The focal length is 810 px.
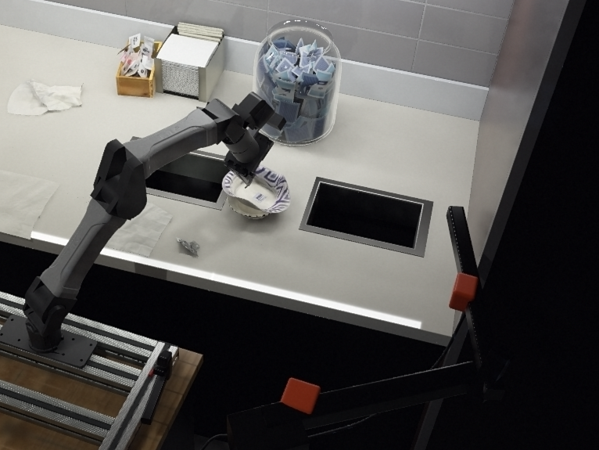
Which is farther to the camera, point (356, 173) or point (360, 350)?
point (356, 173)

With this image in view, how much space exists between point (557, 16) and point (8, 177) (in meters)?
1.298

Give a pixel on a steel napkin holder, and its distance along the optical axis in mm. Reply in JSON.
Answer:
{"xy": [198, 73], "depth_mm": 2098}

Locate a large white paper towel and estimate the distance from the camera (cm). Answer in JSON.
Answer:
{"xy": [8, 213], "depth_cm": 182.3}

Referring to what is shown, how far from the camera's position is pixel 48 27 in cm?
231.5

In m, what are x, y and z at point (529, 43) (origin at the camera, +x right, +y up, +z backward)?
(0.409, 0.322, -1.446)

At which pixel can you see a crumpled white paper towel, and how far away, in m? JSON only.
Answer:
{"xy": [59, 97], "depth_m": 2.102}

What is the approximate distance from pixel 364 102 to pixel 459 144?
28.4 centimetres

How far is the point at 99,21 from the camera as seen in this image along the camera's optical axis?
225.8 centimetres

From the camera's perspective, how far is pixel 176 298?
6.232 feet

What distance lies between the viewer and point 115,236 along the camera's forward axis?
5.888ft

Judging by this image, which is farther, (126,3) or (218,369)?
(126,3)

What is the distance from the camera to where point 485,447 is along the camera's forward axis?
6.182ft

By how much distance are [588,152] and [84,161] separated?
119.4cm

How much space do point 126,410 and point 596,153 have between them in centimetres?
97.0

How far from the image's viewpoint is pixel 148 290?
1904 mm

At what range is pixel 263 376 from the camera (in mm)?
2037

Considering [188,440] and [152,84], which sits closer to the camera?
[188,440]

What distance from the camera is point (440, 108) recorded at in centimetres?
219.2

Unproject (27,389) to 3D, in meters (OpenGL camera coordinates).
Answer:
(-0.529, -0.319, -1.587)
